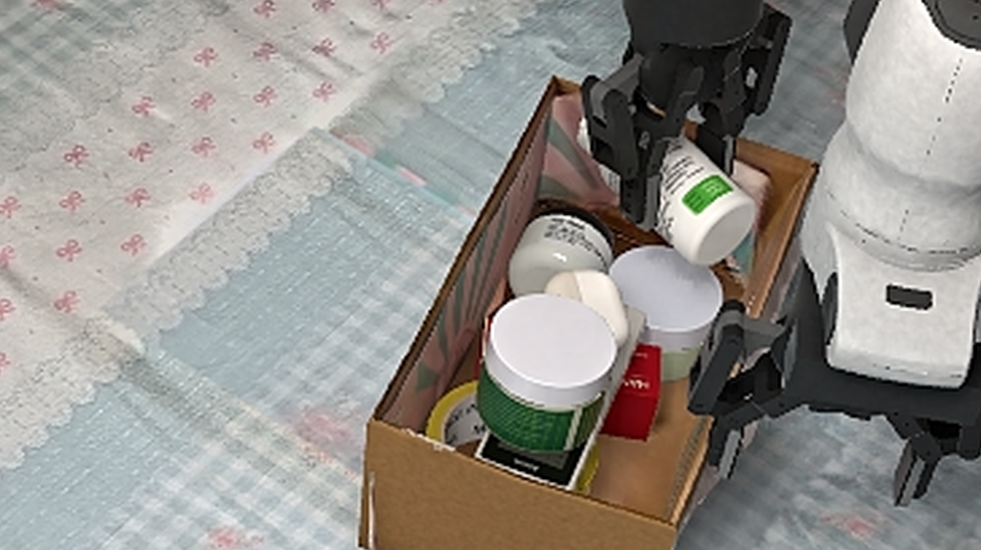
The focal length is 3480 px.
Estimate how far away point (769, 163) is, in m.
1.97
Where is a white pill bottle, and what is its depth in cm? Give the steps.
Pixel: (718, 217)
Edge pixels: (665, 237), (724, 172)
Size in pixels = sqrt((724 - 665)^2 + (237 - 172)^2) = 88 px
True size ≈ 4.7 cm
Depth = focal length * true size / size in pixels = 3480 * 4.7 / 88 = 185.9 cm
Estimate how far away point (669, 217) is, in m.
1.89
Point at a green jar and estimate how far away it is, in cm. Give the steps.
Pixel: (551, 438)
Edge pixels: (474, 397), (595, 423)
Size in pixels = sqrt((595 - 474)^2 + (423 - 397)^2) = 124 px
True size ≈ 6.5 cm
Depth = focal length * true size / size in pixels = 3480 * 6.5 / 124 = 182.4 cm
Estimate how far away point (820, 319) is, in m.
1.63
